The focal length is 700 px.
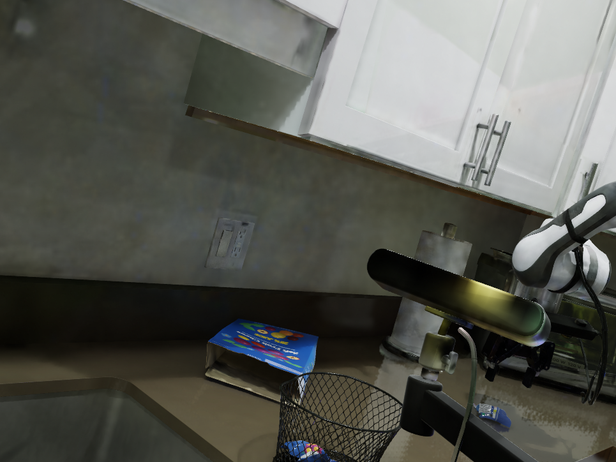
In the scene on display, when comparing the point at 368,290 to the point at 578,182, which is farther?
the point at 368,290

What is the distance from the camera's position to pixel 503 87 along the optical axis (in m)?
1.343

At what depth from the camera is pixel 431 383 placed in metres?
0.638

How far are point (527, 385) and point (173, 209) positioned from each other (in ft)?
2.586

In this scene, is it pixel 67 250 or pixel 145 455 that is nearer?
pixel 145 455

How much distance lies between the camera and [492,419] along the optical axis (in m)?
1.429

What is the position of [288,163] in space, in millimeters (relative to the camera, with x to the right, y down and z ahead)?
(-40, -141, 1453)

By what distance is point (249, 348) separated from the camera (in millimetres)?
1237

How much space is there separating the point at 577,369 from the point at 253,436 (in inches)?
44.67

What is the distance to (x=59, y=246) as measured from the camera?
44.29 inches

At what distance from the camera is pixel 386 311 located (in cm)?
187.0

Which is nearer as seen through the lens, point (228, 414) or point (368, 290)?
point (228, 414)

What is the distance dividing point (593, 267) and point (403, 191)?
2.046 feet

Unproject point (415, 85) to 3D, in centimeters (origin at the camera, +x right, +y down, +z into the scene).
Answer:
(17.7, -24.1, 115.9)

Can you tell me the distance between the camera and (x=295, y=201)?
4.936 ft

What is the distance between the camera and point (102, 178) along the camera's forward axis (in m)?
1.146

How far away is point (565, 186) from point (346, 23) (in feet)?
3.046
